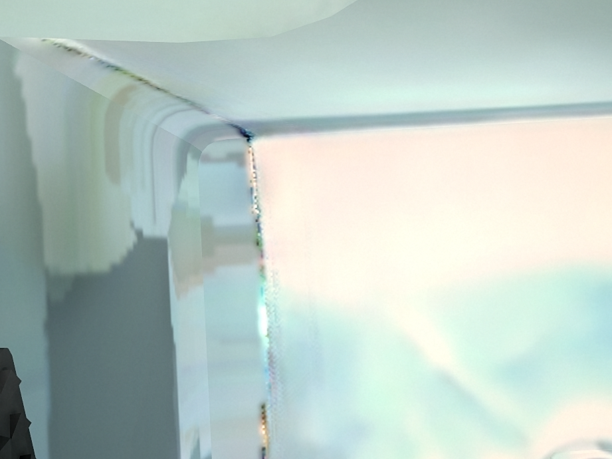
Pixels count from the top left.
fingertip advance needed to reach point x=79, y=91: 9 inches
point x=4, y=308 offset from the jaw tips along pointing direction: 5 inches
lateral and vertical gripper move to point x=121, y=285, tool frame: left: 5 inches and down: 4 inches
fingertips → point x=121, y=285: 11 inches
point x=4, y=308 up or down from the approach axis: down
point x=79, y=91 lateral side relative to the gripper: left
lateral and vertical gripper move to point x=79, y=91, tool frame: left: 5 inches and down: 1 inch
